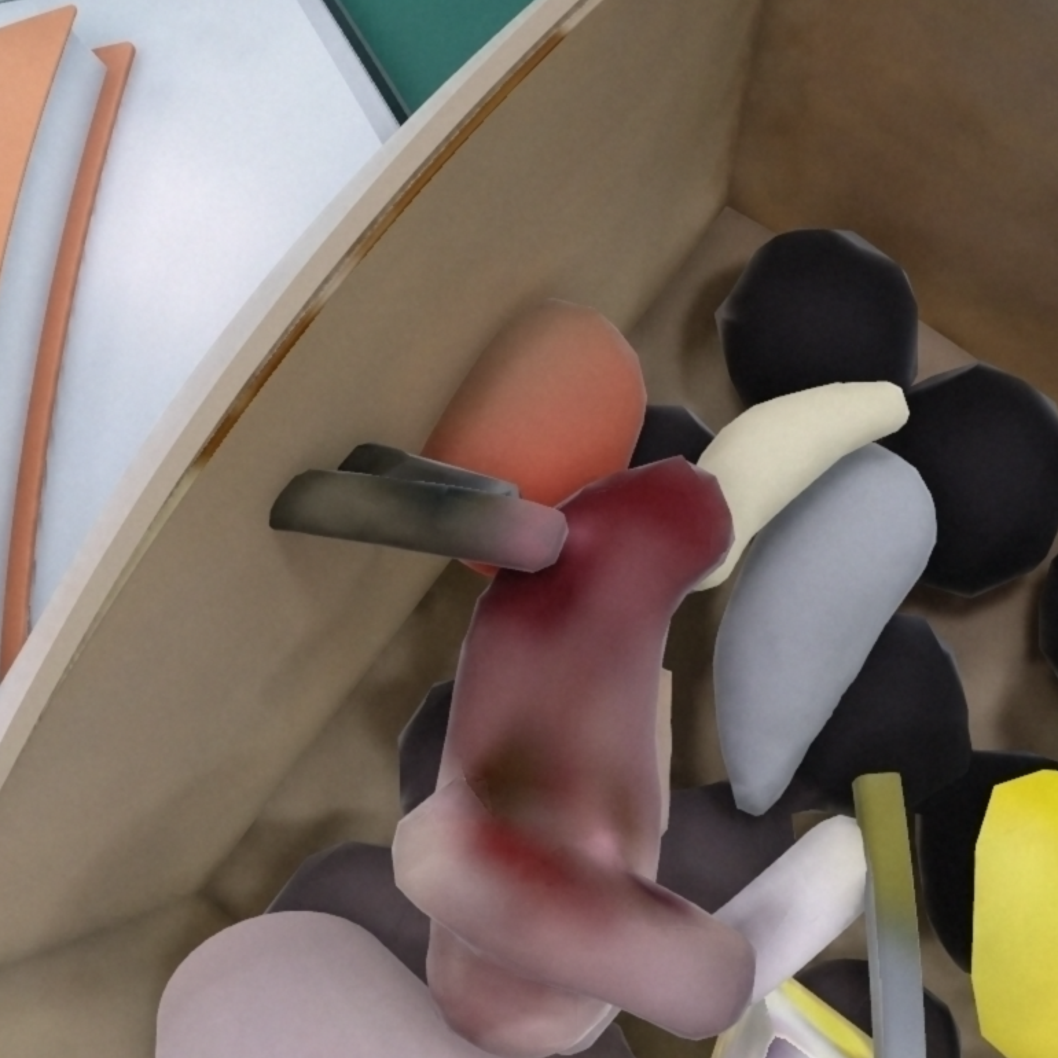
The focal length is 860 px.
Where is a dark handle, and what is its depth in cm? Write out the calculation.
Pixel: (367, 478)
Endpoints: (291, 480), (567, 525)
Span in pixels = √((567 − 291)² + (525 − 480)²) = 280 px
Physical span ≈ 4.0 cm
Distance = focal length × physical span / span in pixels = 860 × 4.0 / 280 = 12.3 cm
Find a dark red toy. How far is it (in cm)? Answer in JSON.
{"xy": [532, 856], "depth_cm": 10.6}
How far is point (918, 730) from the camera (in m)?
0.144
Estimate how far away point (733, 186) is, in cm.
19.5
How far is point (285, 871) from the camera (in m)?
0.212
